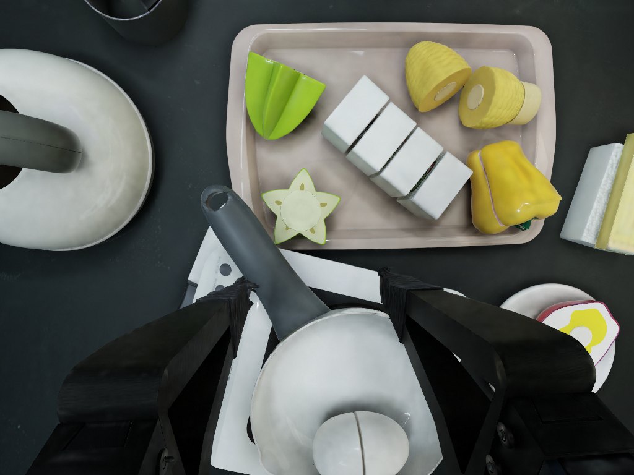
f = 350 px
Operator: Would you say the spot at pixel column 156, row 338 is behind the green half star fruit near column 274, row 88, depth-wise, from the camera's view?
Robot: no
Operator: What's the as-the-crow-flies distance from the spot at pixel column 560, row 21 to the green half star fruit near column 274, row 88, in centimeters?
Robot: They're about 21.4 centimeters apart.
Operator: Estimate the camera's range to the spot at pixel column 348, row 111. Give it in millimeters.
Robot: Estimated at 209 millimeters.
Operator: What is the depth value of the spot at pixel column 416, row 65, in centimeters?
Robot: The depth is 21.8 centimeters.
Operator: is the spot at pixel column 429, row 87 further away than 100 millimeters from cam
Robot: yes
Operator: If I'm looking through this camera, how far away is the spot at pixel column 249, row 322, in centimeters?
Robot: That's 22.4 centimeters.
